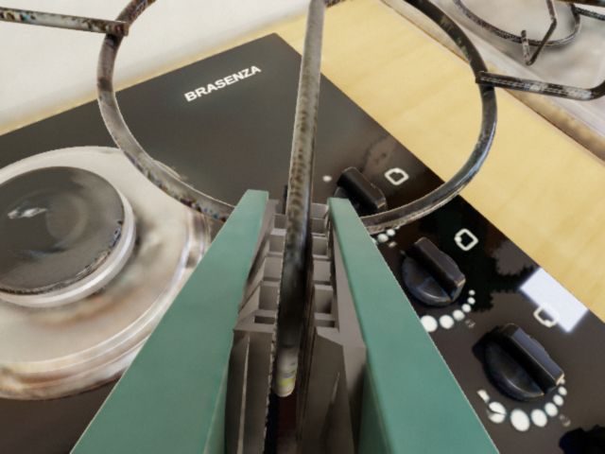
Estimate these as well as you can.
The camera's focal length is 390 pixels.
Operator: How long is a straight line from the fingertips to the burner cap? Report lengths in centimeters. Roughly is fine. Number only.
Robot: 15
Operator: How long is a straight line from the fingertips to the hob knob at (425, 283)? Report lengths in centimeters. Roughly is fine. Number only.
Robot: 15
